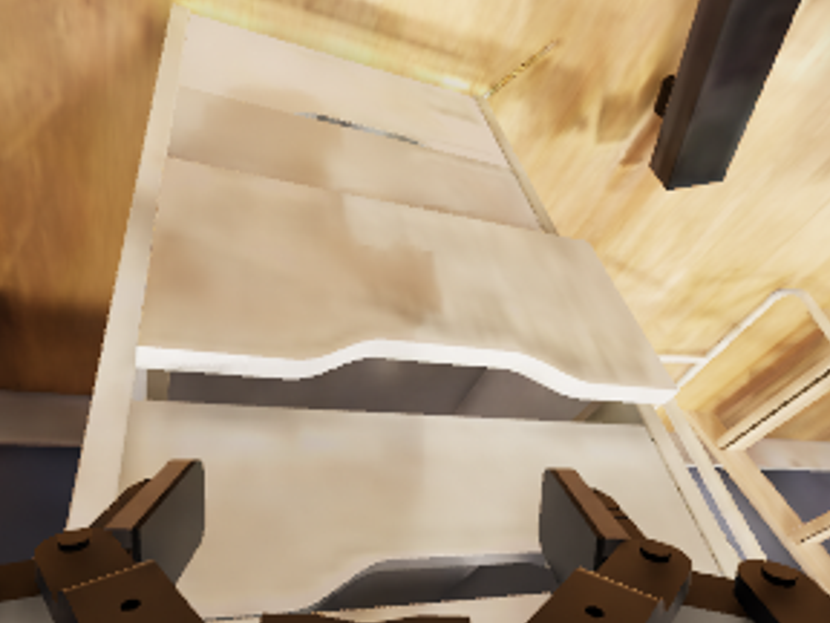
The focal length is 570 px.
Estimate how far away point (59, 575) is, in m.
0.089
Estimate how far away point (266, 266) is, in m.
0.320
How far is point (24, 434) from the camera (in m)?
0.958
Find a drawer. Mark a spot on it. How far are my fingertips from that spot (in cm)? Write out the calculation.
Where the fingertips would meet: pixel (373, 492), depth ≈ 15.1 cm
Drawer: pixel (419, 122), depth ≈ 59.6 cm
Ahead = object depth - fingertip depth = 59.6 - 15.1 = 44.5 cm
Right of the fingertips ≈ 2.4 cm
Down from the fingertips ≈ -26.6 cm
Total distance = sqrt(ahead^2 + right^2 + down^2) = sqrt(44.5^2 + 2.4^2 + (-26.6)^2) = 51.9 cm
